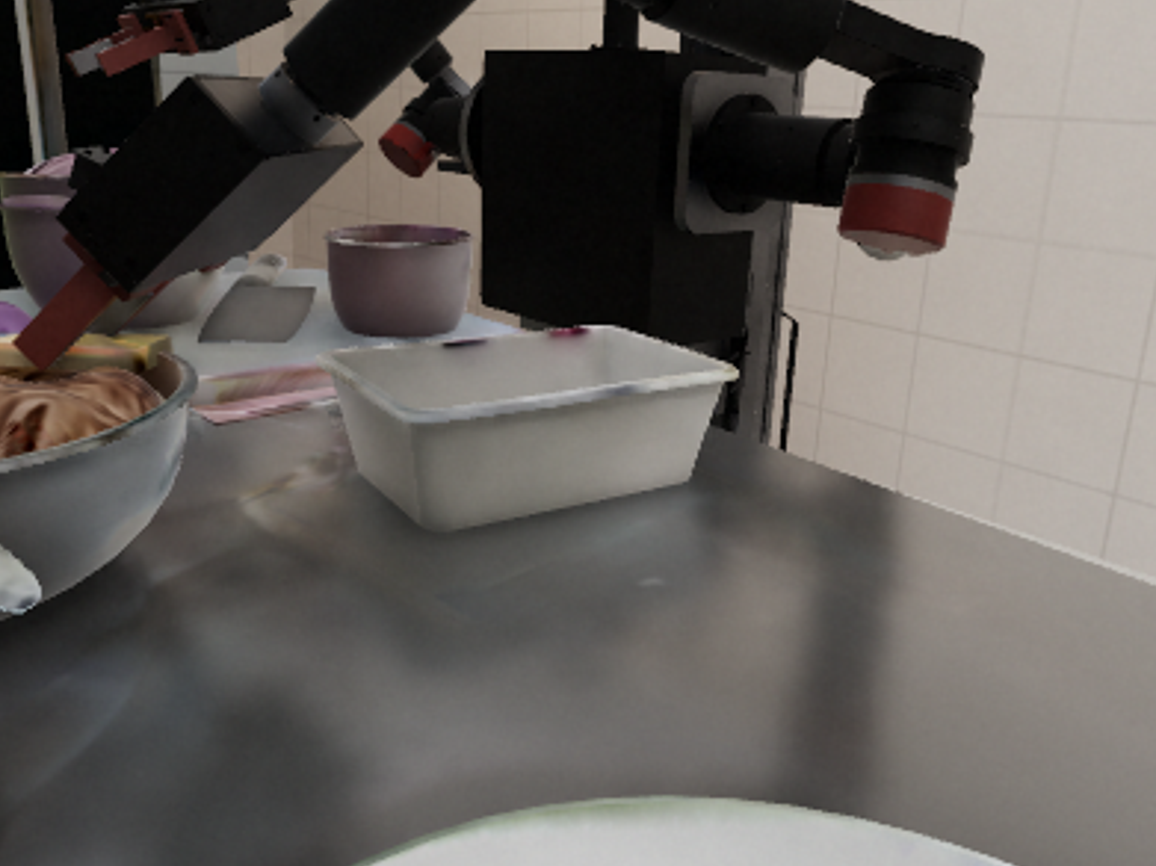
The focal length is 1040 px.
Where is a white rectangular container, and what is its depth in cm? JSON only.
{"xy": [489, 415], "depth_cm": 52.2}
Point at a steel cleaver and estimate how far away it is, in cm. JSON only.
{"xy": [273, 317], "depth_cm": 90.0}
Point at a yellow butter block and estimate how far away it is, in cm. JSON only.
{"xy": [107, 347], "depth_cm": 51.0}
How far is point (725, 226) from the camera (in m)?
1.055
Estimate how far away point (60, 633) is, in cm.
43.1
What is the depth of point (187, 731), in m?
0.371
